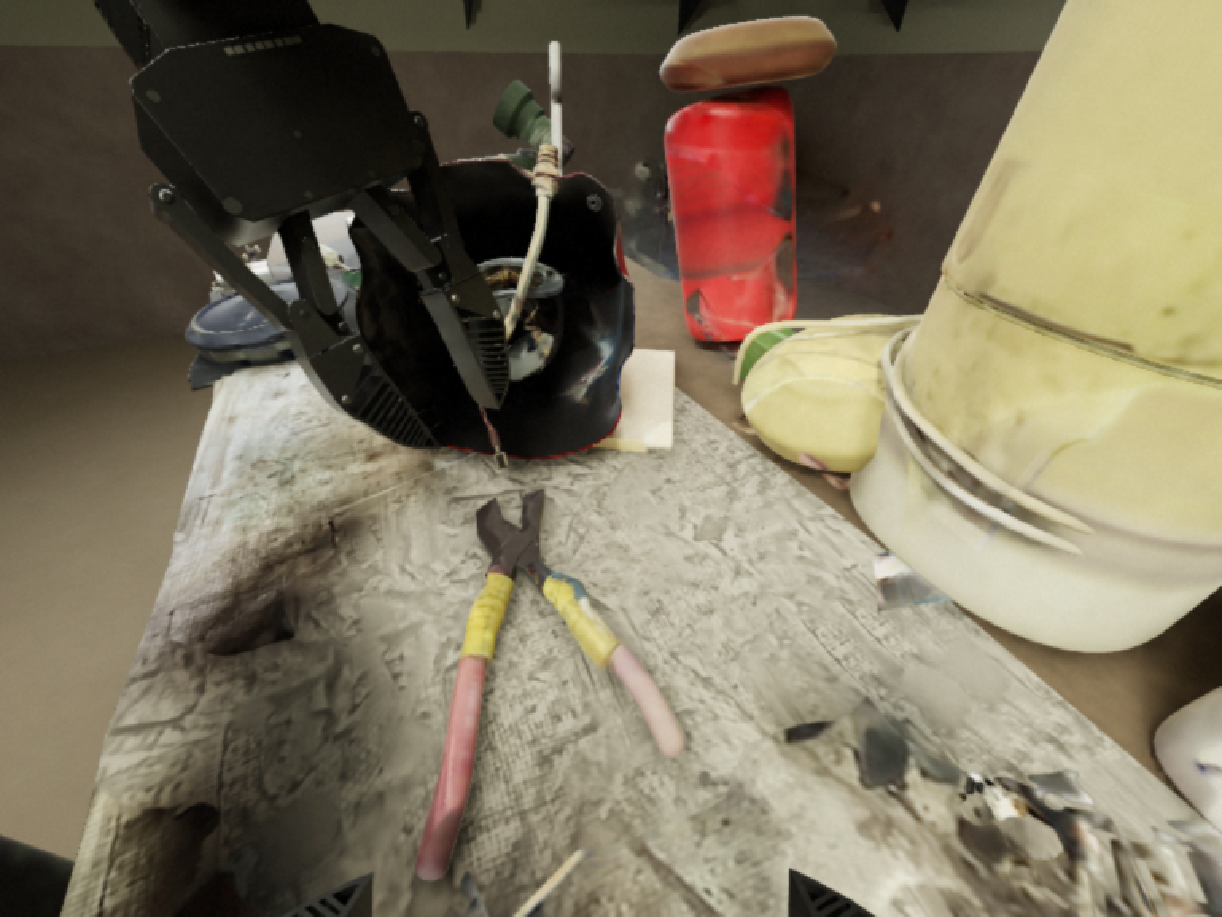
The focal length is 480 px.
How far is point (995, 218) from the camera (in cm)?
22.4
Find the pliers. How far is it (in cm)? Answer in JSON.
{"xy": [441, 823], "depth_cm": 19.3}
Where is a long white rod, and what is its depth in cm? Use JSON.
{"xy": [556, 115], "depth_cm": 81.7}
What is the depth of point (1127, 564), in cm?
22.4
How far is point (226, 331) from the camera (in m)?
0.490
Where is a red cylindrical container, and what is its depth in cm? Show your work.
Location: (750, 206)
Edges: (673, 215), (795, 211)
Size in the image = √((795 − 673)² + (215 − 211)²) = 122 px
Physical size ≈ 12.0 cm
Depth = focal length × physical size ÷ size in the image = 480 × 12.0 ÷ 122 = 47.2 cm
